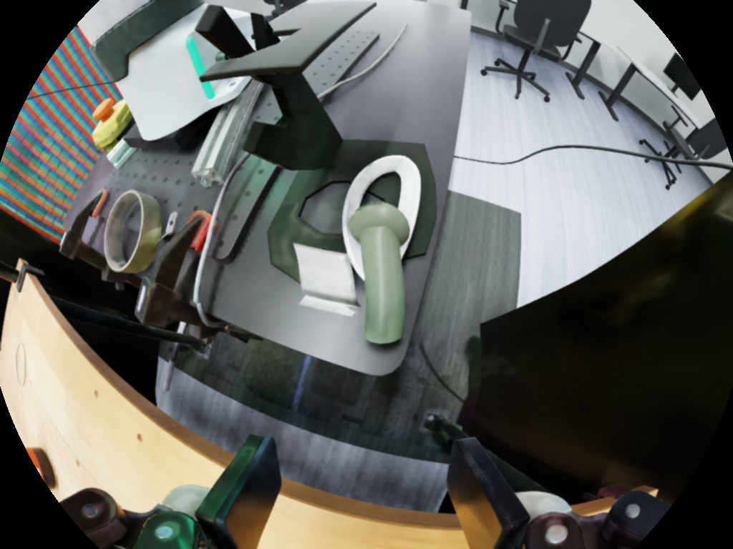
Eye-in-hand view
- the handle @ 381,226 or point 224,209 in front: The handle @ 381,226.
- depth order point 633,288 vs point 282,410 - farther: Point 282,410.
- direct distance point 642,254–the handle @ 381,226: 17 inches.
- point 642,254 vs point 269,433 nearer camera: Point 642,254.
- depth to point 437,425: 34 inches.
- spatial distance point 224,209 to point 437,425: 39 inches.
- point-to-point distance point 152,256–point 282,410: 36 inches.
